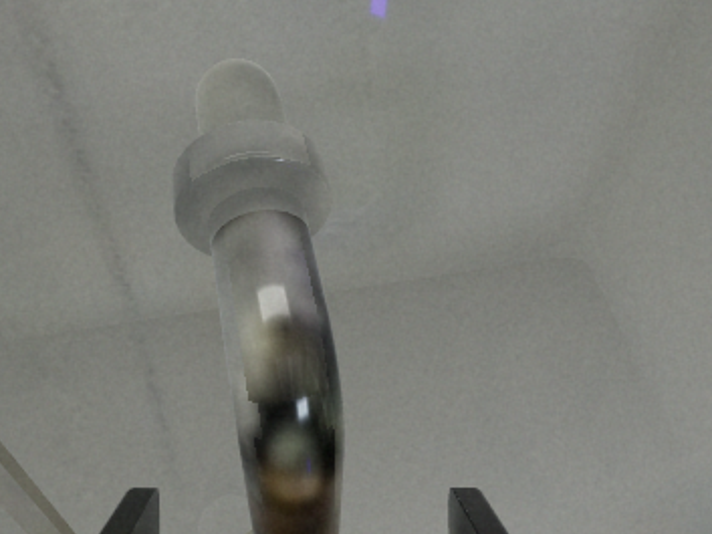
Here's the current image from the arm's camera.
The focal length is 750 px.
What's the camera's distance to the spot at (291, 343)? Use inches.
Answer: 5.2 in
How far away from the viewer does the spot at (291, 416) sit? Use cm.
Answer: 13.3 cm
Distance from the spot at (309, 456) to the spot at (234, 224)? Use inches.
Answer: 1.9 in
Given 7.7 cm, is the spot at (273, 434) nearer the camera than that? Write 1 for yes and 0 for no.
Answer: 0
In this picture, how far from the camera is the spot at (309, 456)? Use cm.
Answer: 13.6 cm
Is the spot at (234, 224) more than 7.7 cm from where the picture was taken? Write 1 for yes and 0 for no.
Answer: 1
